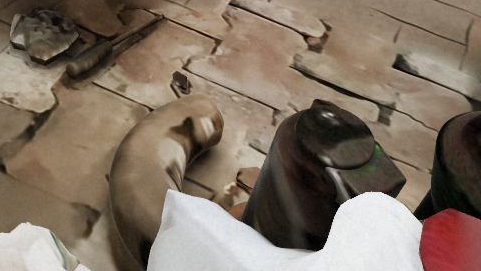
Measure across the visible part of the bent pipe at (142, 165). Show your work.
True size: about 9.7 cm
Endpoints: (116, 150), (181, 187)
Size in pixels = sqrt((181 - 116)^2 + (187 - 150)^2) = 75 px
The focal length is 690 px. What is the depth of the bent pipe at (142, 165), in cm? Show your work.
Distance from the camera = focal length * true size / size in pixels = 690 * 9.7 / 75 = 89.2 cm
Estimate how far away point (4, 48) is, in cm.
105.4
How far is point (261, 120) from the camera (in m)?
1.029
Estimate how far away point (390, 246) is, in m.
0.592
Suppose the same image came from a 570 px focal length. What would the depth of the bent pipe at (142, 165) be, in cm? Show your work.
Distance from the camera = focal length * true size / size in pixels = 570 * 9.7 / 75 = 73.7 cm
